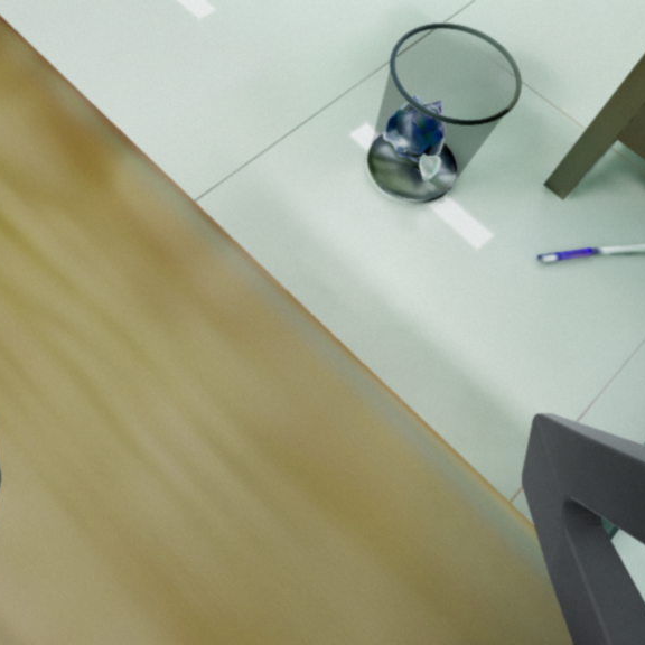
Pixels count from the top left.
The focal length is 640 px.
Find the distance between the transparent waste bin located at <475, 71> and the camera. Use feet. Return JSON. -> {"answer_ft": 4.0}
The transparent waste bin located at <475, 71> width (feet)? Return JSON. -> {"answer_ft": 0.7}
